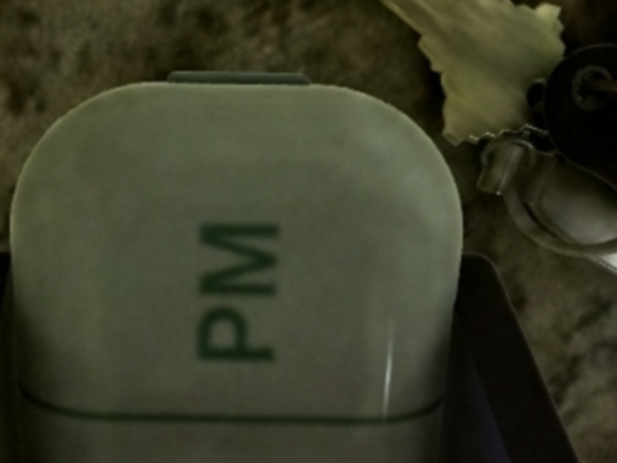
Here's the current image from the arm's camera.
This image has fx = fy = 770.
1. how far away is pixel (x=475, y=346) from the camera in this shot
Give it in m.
Approx. 0.073m.
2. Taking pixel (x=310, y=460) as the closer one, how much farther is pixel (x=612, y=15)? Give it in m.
Approx. 0.061m.
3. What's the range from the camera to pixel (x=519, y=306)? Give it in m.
Approx. 0.145m.
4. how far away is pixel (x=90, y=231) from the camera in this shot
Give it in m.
Approx. 0.066m.
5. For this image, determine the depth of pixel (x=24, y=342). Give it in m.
Approx. 0.072m.
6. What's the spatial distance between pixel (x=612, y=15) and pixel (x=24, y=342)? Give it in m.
Approx. 0.109m.
